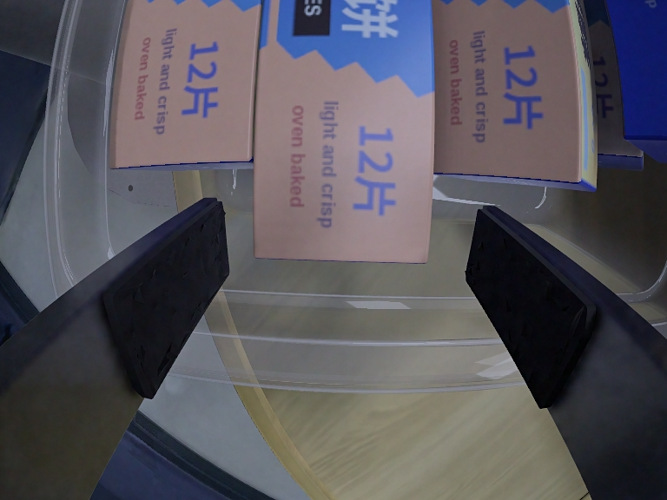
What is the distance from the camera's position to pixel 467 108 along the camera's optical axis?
95mm

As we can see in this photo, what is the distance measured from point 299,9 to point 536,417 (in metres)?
0.318

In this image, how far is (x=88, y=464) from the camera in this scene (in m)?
0.033

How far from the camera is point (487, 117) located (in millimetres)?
91

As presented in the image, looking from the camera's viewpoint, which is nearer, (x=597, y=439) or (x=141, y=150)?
(x=597, y=439)

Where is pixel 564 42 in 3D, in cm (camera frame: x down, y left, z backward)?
(-5.8, -6.5, -6.7)

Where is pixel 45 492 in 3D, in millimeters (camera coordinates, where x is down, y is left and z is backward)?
(30, 35, -23)

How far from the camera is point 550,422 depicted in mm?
231

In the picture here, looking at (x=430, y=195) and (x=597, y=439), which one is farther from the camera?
(x=430, y=195)

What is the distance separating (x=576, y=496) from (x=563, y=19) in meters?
0.469

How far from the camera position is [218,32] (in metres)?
0.090

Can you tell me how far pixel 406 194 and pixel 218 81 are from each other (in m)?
0.068

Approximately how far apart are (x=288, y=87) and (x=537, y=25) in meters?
0.078

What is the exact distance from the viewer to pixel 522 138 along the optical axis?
84 mm

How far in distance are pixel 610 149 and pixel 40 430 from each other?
0.167m

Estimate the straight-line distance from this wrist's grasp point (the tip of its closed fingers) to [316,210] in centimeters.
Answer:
1.6

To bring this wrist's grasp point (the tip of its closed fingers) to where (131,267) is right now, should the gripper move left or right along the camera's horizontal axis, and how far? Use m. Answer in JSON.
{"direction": "left", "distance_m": 0.038}

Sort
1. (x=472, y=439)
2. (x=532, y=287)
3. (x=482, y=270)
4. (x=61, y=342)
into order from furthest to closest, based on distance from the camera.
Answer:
(x=472, y=439) > (x=482, y=270) > (x=532, y=287) > (x=61, y=342)

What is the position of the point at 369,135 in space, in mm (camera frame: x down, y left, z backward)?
(-34, -11, -96)

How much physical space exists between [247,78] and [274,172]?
3.1 cm

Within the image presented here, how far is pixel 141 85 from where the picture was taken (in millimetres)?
93

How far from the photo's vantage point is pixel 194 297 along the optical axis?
0.234ft

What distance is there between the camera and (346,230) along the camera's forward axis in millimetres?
101

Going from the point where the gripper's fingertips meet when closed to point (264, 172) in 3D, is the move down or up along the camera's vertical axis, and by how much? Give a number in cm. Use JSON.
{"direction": "up", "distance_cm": 2.1}

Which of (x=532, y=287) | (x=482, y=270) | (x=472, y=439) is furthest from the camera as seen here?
(x=472, y=439)

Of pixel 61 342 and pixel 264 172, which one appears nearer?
pixel 61 342

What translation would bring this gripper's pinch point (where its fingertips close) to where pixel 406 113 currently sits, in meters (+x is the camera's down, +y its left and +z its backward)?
(-0.038, -0.017, -0.002)
